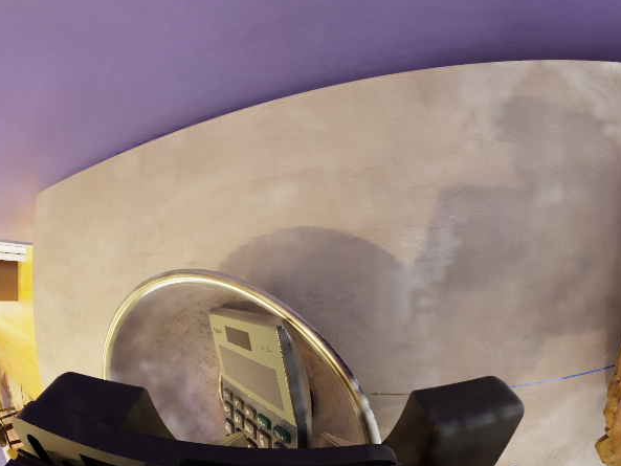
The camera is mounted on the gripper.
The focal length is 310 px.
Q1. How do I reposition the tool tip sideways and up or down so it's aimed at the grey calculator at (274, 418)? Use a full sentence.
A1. Aligning the claw with the grey calculator at (274, 418) in the gripper's frame takes 0.4cm to the left and 0.8cm up.

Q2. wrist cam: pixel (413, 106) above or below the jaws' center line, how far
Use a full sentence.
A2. The up/down offset of pixel (413, 106) from the tool axis, in the gripper's frame, is 17.5cm up.

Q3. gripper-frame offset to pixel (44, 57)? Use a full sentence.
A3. Seen from the gripper's frame, the fingertips reach pixel (44, 57) by moving 17.3cm to the left, 22.1cm up and 6.5cm forward.

